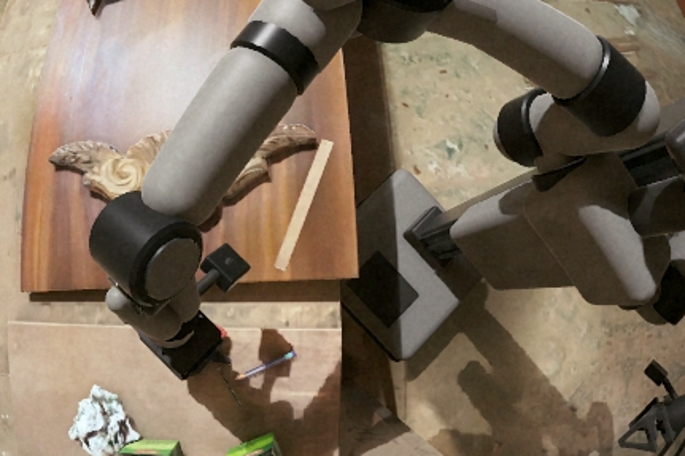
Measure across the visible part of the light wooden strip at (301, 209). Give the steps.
Real size ≈ 20.1 cm
Endpoints: (279, 268), (327, 141)
Size in the image = √((327 - 279)² + (268 - 141)²) = 136 px
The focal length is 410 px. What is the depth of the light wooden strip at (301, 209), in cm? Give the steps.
Depth = focal length × real size / size in the image = 410 × 20.1 / 136 = 60.6 cm
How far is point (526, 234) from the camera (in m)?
0.537
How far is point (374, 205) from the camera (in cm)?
126.1
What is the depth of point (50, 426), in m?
0.563
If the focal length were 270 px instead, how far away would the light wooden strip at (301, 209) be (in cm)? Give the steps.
Depth = focal length × real size / size in the image = 270 × 20.1 / 136 = 39.9 cm
